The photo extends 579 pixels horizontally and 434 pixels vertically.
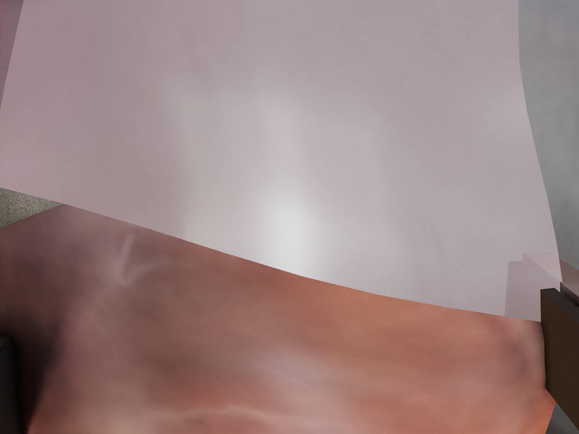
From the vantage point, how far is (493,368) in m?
0.064

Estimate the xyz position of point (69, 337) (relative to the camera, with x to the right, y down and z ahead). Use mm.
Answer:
(-24, 13, 57)

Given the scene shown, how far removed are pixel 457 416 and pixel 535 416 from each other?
0.040ft

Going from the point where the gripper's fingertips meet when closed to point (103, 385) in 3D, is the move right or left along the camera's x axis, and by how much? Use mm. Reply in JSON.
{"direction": "left", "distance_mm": 21}

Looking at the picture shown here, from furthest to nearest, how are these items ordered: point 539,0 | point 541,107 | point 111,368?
point 539,0
point 541,107
point 111,368

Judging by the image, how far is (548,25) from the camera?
28.1 centimetres

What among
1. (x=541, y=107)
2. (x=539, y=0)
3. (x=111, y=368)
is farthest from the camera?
(x=539, y=0)

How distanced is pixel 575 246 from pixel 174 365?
236 millimetres

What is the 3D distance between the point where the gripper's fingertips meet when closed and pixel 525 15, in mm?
268

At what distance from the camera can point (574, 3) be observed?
11.26 inches

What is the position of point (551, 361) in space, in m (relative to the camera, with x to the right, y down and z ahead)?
(0.033, 0.018, 0.065)

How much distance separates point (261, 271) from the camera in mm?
60

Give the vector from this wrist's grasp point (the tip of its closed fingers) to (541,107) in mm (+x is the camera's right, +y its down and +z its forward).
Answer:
(127, -69, 185)

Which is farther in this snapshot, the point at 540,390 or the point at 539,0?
the point at 539,0

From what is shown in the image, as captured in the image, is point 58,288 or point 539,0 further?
point 539,0

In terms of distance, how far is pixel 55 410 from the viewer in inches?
2.27

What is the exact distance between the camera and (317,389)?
0.059 m

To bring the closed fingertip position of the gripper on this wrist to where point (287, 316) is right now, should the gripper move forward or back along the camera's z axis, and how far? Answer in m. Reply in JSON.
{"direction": "back", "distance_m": 0.022}

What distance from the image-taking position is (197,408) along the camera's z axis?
0.188ft

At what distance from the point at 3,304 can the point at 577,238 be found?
0.819ft

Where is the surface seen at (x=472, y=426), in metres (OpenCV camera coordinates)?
(0.022, 0.025, 0.062)

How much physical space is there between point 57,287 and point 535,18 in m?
0.299

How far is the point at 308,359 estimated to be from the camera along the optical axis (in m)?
0.059

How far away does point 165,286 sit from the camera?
0.188 feet

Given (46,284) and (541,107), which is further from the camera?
(541,107)

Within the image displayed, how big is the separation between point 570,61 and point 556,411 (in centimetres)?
17.6
